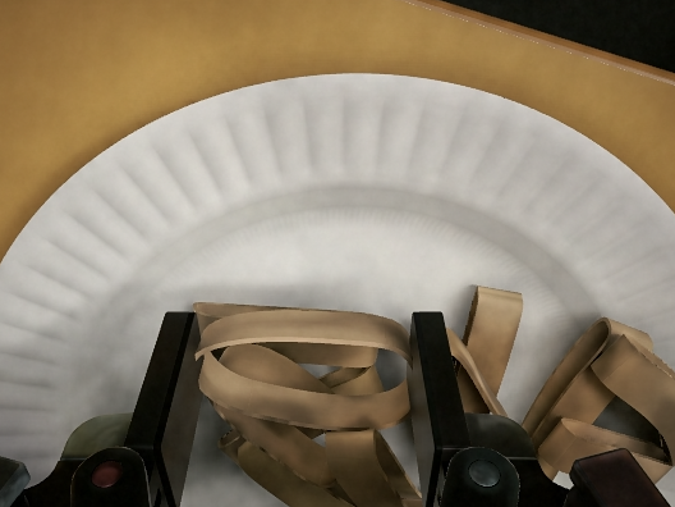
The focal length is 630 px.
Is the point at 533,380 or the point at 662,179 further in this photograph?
the point at 533,380

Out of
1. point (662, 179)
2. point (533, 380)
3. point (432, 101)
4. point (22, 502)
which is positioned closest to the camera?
point (22, 502)

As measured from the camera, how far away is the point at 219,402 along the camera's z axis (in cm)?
14.6

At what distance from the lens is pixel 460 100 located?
0.149m

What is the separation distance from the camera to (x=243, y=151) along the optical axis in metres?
0.156

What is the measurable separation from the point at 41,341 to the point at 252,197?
73 mm

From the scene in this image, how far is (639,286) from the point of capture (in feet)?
0.554

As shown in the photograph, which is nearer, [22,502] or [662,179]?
[22,502]

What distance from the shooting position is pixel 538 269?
17.5cm

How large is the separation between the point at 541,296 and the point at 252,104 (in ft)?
0.321

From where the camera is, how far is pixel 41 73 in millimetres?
162

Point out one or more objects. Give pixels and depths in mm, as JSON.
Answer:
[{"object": "rubber bands", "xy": [283, 402], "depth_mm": 153}, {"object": "rubber band", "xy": [487, 350], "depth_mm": 178}]

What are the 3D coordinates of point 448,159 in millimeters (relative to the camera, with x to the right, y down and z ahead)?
(28, -24, 157)

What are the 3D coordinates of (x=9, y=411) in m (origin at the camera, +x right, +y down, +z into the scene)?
(-0.096, 0.046, 0.182)

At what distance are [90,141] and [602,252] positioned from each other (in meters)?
0.140

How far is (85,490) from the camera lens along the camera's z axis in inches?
3.97

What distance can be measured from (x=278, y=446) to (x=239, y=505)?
0.048 m

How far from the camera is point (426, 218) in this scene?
17.2cm
